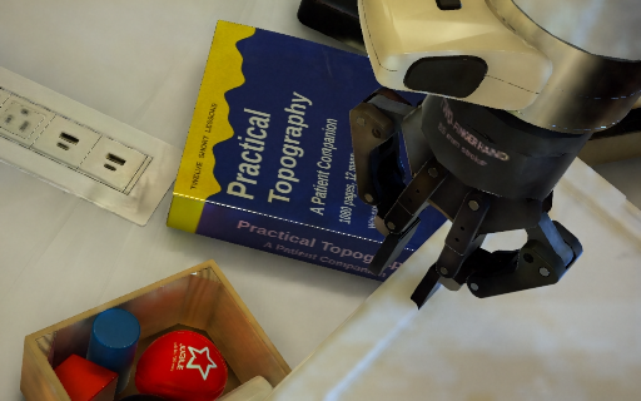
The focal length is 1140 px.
**Question:** Looking at this photo, what's the depth of the point at <368, 226> (mm)?
**Answer:** 806 millimeters.

**Question:** For this image, determine the depth of the red juggling ball at <198, 380>. Measure in mm.
**Answer:** 690 millimeters.

**Question:** Which of these two is further from the camera: the standing blue cylinder at <119, 335>, the point at <114, 123>?
**Answer:** The point at <114, 123>.

